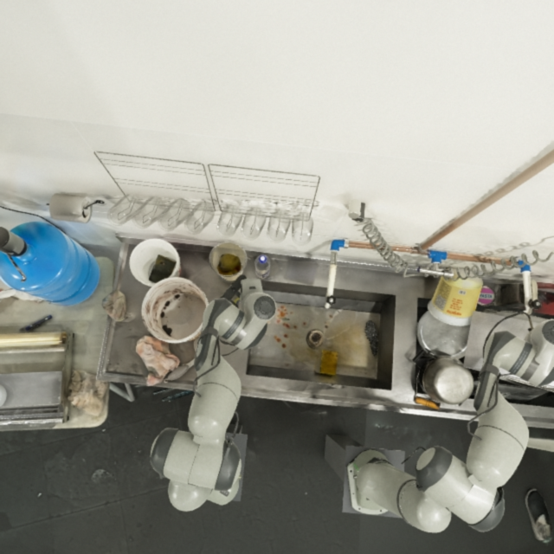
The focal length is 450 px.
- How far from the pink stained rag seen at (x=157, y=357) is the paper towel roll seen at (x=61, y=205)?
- Approx. 2 ft
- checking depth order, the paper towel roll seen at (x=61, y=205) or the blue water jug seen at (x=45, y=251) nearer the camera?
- The paper towel roll
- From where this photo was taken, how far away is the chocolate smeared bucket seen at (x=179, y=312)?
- Approx. 6 ft
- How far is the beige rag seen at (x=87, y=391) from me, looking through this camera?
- Approx. 6 ft
